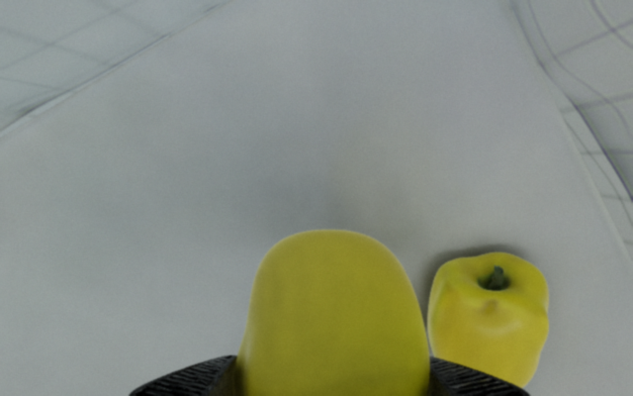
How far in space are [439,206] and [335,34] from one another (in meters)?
0.15

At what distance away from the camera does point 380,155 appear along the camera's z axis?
328 millimetres

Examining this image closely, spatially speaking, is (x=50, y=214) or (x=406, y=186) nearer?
(x=406, y=186)

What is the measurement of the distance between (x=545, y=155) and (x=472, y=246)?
82 mm

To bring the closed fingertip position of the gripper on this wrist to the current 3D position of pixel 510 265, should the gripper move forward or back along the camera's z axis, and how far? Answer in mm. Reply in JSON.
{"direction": "forward", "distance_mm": 90}

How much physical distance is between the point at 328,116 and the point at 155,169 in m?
0.14

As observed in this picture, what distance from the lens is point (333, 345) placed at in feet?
0.50

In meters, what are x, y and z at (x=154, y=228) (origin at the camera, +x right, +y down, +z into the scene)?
(-0.125, 0.023, 0.346)

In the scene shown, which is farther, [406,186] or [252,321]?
[406,186]

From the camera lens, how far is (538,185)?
323mm

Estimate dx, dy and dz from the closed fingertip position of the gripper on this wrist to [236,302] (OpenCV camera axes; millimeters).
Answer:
(-66, 9, 142)

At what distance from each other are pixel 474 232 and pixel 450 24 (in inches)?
5.89

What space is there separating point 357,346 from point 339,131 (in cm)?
20.1

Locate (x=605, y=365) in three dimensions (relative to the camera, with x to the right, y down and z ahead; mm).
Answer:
(216, 125, 333)

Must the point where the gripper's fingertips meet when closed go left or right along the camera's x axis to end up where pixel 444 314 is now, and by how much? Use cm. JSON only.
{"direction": "right", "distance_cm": 7.5}

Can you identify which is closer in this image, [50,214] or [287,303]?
[287,303]

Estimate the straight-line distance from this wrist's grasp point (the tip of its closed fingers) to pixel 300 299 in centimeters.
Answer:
5.5

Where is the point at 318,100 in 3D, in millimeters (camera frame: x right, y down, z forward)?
(2, -71, 327)

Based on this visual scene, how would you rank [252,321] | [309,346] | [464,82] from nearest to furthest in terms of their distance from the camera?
[309,346]
[252,321]
[464,82]

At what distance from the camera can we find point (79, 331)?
1.181 feet

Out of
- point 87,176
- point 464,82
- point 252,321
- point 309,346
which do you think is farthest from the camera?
point 87,176

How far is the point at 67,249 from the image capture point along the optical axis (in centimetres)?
35.3

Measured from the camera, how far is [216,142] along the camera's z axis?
0.34m

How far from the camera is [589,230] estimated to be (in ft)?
1.06

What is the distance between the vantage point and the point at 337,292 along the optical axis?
0.16m

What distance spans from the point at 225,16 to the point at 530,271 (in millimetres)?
275

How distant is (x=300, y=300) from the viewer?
16.4 cm
